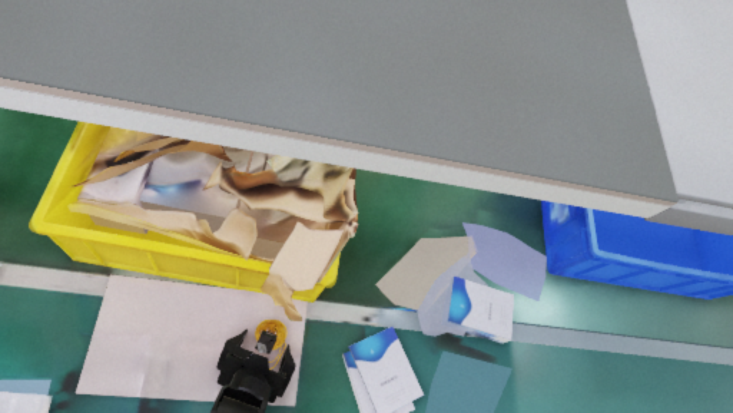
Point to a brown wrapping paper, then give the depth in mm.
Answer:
(329, 185), 714 mm

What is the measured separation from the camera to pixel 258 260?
0.751 meters

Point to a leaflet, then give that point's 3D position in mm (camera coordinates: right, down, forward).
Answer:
(401, 383), at (67, 338, 882)

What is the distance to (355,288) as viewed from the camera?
0.949 metres

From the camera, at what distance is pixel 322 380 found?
85.7 cm

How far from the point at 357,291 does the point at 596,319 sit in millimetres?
568

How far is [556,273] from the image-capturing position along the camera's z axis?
1069mm

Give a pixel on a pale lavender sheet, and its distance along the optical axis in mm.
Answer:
(513,255), 1040 mm

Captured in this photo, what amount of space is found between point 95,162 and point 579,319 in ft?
3.418

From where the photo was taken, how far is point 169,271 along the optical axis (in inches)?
33.52

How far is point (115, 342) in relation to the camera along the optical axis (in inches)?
31.32

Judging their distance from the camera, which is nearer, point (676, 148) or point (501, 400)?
point (676, 148)

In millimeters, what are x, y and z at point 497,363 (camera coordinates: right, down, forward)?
(272, 325, 956)

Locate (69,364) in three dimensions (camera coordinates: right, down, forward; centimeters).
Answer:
(-49.5, 26.4, 76.8)

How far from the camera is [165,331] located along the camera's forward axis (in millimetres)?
822

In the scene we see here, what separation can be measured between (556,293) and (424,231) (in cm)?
33.9

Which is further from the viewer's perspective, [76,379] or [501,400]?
[501,400]

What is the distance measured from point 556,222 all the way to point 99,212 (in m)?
0.951

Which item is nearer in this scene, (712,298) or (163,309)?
(163,309)

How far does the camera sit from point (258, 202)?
699 mm
